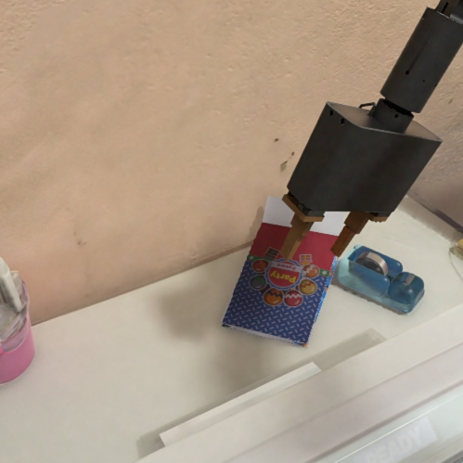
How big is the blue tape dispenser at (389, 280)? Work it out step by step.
True span ≈ 12.3 cm
Endpoints: (341, 258), (423, 297)
Span in the image = √((423 - 341)² + (297 - 258)²) = 91 px
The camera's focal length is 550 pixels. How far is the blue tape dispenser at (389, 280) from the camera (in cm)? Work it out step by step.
Distance = focal length × true span / span in the image = 550 × 12.3 / 91 = 74.3 cm
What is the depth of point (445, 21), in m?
0.448
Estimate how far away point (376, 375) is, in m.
0.518
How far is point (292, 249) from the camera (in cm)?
56.2
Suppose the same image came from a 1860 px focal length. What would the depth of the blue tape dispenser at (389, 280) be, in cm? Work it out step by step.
Distance = focal length × true span / span in the image = 1860 × 12.3 / 91 = 251.4 cm
